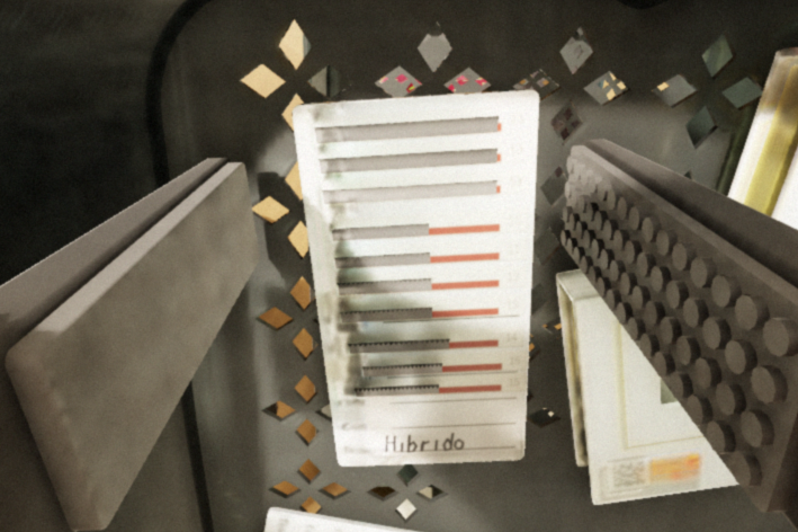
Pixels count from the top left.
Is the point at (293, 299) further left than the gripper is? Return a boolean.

true

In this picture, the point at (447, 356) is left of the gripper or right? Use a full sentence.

Relative to the gripper, the point at (447, 356) is on the right.

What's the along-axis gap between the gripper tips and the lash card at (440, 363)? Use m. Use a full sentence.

The forward offset of the lash card at (440, 363) from the gripper's fingertips along the tool axis is 0.006 m.

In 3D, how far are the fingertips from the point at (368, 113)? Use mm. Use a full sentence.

The distance from the fingertips to the point at (368, 113) is 19 mm.

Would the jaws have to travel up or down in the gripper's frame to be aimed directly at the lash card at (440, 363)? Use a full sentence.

For pointing at the lash card at (440, 363), the required vertical shift in gripper coordinates is down.

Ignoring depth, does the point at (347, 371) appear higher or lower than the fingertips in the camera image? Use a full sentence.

The point at (347, 371) is lower in the camera image.

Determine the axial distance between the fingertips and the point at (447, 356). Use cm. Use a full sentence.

Moving straight along its axis, the tool tip reaches the level of the point at (447, 356) after 0.8 cm.

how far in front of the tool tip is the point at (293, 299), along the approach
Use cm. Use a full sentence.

The fingertips would draw even with the point at (293, 299) after a forward move of 1.0 cm.

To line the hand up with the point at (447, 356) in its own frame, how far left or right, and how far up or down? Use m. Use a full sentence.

The sideways and vertical offset from the gripper's axis to the point at (447, 356) is 0.011 m right and 0.045 m down.

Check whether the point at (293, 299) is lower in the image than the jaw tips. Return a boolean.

True.

